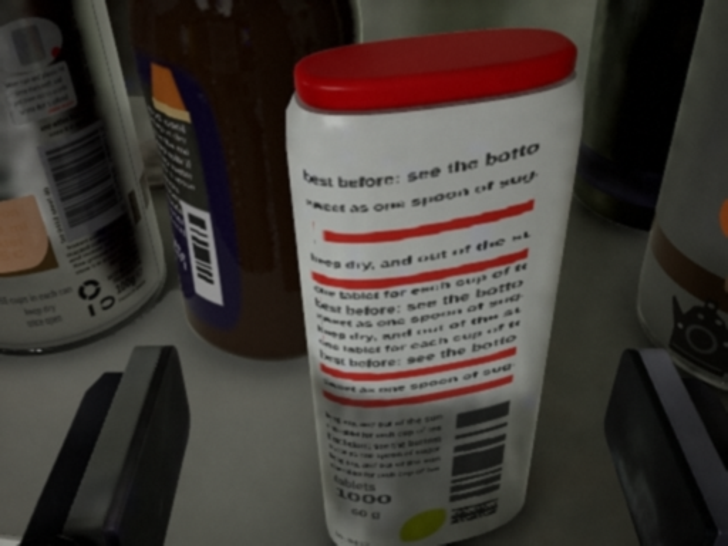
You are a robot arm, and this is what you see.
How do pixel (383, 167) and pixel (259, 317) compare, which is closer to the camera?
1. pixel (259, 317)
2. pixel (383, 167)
2.
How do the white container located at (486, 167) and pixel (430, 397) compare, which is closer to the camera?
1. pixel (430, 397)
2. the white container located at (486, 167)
2.
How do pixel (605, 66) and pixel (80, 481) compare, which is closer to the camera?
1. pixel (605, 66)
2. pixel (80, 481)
2.
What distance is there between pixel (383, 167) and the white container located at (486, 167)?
1.7 cm
